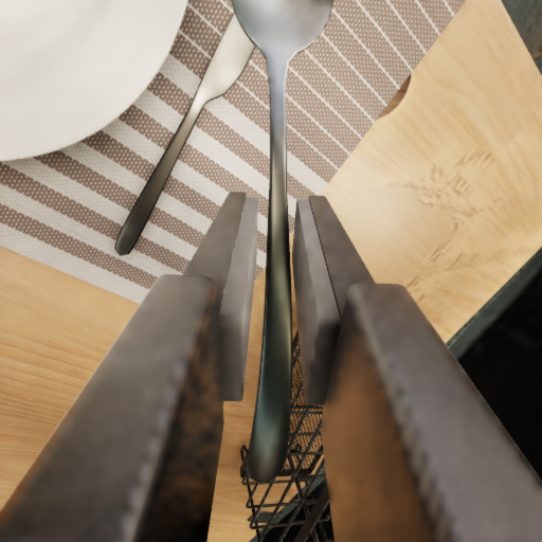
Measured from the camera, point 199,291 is 3.6 cm away.
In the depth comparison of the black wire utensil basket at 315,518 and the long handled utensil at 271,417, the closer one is the long handled utensil.
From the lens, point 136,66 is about 14.8 cm away.
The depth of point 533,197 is 29.0 cm.
